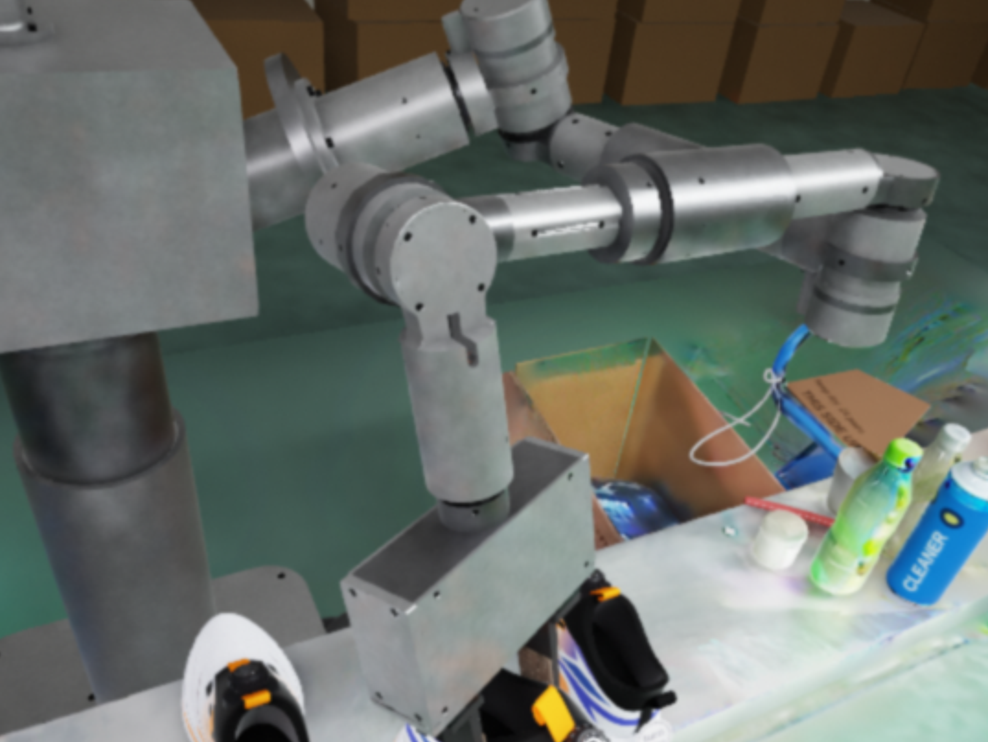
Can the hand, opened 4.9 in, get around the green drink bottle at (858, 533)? yes
